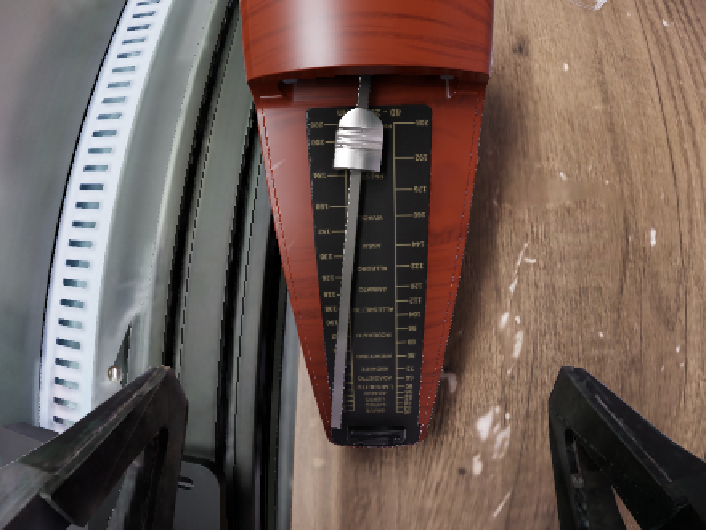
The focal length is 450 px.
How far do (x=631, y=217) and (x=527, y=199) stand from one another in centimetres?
6.0

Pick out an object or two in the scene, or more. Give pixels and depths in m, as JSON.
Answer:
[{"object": "dark red metronome", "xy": [331, 13], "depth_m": 0.120}]

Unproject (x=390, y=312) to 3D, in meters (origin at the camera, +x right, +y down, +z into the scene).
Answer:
(0.013, 0.016, 0.156)

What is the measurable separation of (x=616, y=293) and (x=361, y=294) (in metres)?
0.134

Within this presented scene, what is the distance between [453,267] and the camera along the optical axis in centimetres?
15.3

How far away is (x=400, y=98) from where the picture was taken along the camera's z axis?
14.1 centimetres

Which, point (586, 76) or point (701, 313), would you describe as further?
point (586, 76)

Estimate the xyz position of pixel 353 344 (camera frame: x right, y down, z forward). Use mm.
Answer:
(0, 28, 159)

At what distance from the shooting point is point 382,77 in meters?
0.141

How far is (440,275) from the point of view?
154 mm

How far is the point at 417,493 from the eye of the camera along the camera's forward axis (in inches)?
7.42

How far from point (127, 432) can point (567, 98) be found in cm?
24.5

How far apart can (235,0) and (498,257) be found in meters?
0.223

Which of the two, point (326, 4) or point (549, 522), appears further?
point (549, 522)

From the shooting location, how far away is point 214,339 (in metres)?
0.205

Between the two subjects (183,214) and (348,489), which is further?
(183,214)

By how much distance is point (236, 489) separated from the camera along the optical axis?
0.633 feet

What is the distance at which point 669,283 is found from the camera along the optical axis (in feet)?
0.643
